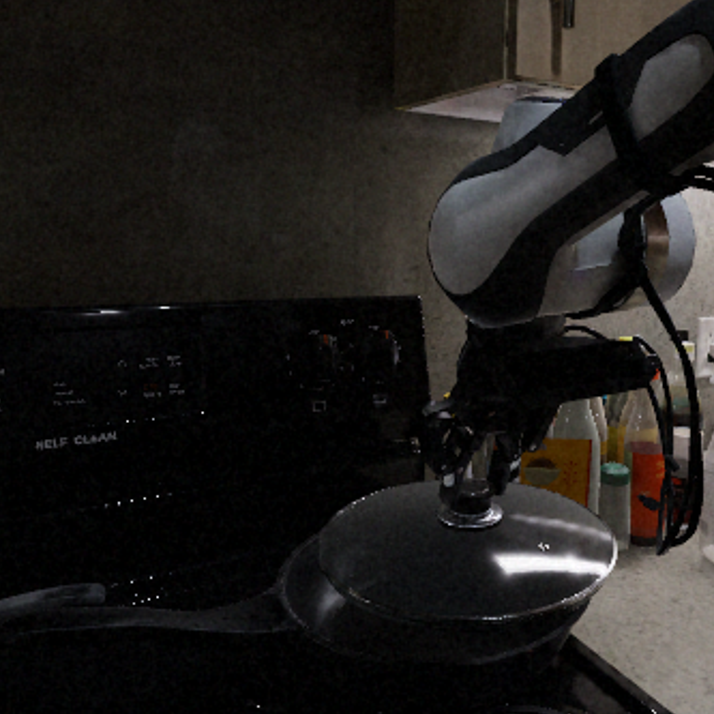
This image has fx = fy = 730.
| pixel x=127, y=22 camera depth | 0.850 m. |
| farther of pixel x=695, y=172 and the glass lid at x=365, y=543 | The glass lid at x=365, y=543. |
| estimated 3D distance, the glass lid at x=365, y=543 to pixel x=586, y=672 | 0.220 m. |
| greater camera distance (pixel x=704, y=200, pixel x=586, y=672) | Pixel x=704, y=200. |
